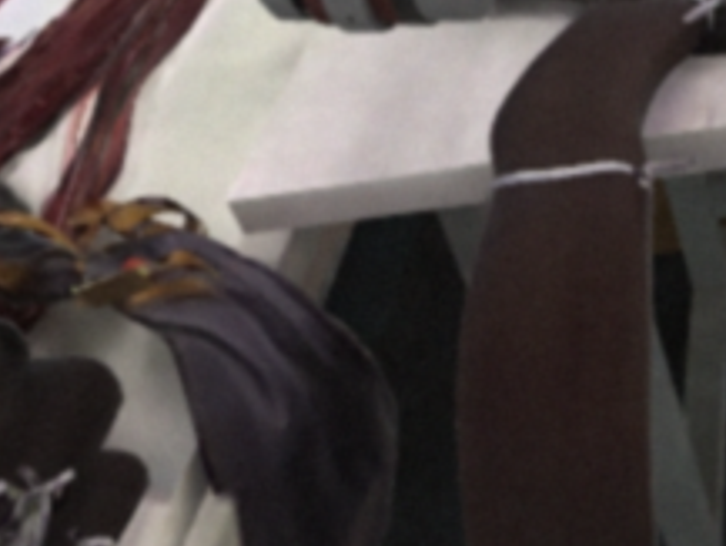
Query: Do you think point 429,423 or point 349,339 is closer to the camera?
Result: point 349,339
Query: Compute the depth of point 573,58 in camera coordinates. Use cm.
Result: about 95.8 cm
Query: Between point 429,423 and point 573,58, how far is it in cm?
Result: about 108.0 cm
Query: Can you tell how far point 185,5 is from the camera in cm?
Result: about 161.4 cm
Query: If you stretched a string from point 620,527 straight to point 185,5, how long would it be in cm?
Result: about 105.3 cm
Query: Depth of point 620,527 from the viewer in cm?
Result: about 76.7 cm
